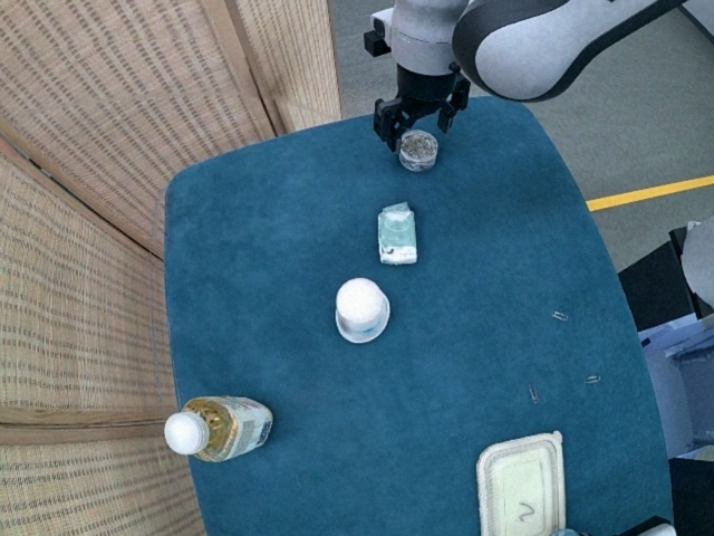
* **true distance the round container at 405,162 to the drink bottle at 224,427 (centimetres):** 44.2
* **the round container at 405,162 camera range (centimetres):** 53.9
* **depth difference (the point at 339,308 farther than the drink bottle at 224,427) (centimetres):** 10.1
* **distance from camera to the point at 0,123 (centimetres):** 37.8
